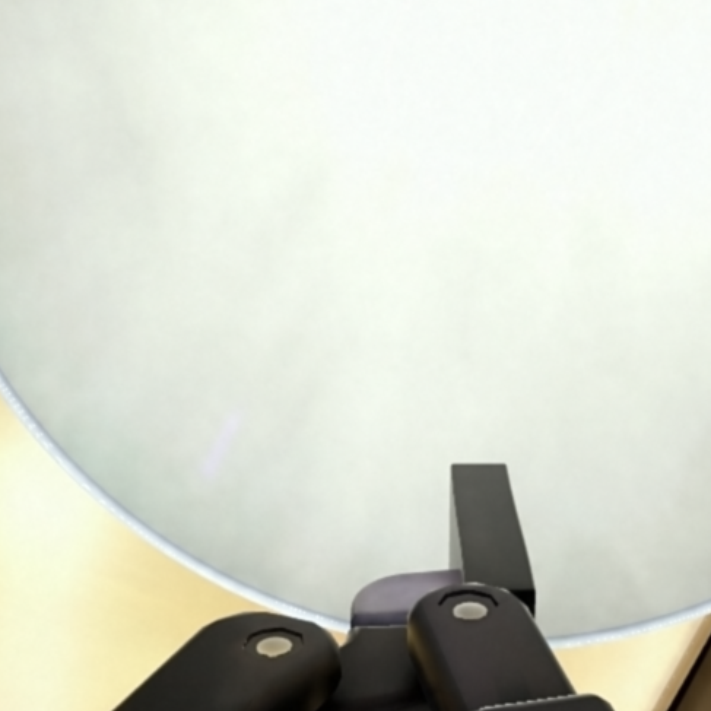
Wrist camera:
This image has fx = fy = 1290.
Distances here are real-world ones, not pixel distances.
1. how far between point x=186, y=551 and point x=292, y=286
2.3 inches.
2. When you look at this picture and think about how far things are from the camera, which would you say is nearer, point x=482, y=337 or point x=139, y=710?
Point x=139, y=710.
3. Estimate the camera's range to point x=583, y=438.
9.2 inches.
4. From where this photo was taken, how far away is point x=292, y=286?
9.5 inches.
